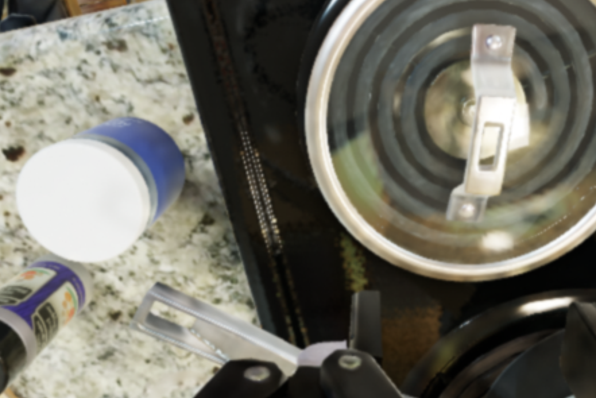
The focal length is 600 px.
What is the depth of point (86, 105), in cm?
37.4
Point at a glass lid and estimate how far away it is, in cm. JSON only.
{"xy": [440, 82], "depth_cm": 29.0}
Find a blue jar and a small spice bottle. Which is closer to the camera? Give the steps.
Blue jar: at (150, 147), depth ≈ 34.3 cm
Small spice bottle: at (61, 279), depth ≈ 38.2 cm
Comparison: 34.3 < 38.2
Answer: blue jar
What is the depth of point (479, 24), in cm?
27.8
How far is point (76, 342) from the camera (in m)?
0.431
